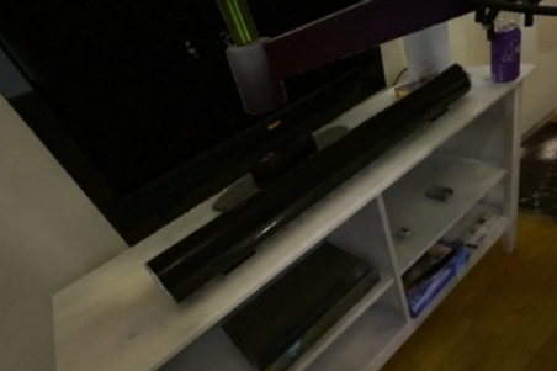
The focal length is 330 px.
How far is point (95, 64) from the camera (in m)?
0.523
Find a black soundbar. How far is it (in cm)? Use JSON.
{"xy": [272, 206], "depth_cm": 56.8}
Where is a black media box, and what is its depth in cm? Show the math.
Pixel: (301, 302)
Endpoints: (244, 357), (352, 254)
Apparent size = sqrt((352 - 244)^2 + (357 - 254)^2) = 149 px
Real size ≈ 35.3 cm
Depth = focal length * real size / apparent size = 330 * 35.3 / 149 = 78.2 cm
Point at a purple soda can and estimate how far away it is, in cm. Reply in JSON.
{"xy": [503, 47], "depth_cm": 78.5}
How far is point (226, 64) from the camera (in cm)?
65.6
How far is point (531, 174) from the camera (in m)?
1.584
